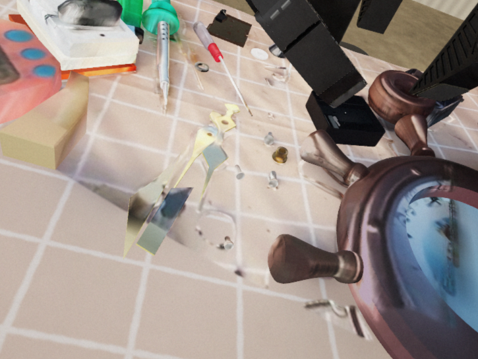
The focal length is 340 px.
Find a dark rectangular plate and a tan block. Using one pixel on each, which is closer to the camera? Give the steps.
Dark rectangular plate: pixel (221, 24), depth ≈ 37.9 cm
Tan block: pixel (19, 140), depth ≈ 17.9 cm
Comparison: 17.9 < 37.9
Closer: tan block
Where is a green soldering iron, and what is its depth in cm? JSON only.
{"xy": [159, 12], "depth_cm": 30.8}
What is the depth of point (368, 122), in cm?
31.0
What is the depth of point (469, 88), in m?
0.22
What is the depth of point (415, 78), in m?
0.32
